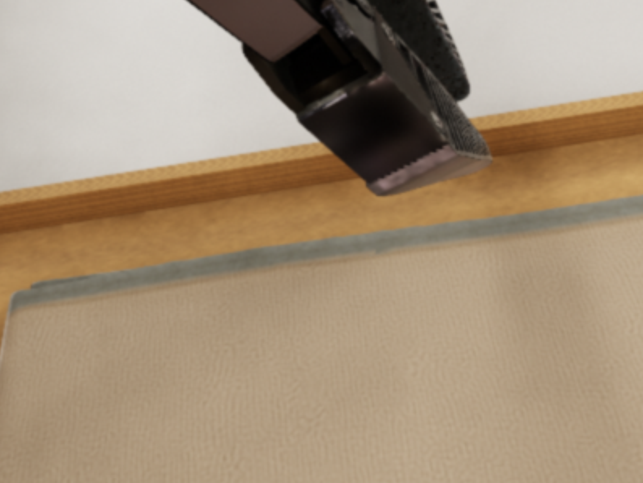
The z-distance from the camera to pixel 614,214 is 11.8 inches.
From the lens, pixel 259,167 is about 13.3 inches away.
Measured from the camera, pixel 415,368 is 10.6 inches away.
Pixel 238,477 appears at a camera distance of 10.0 inches.
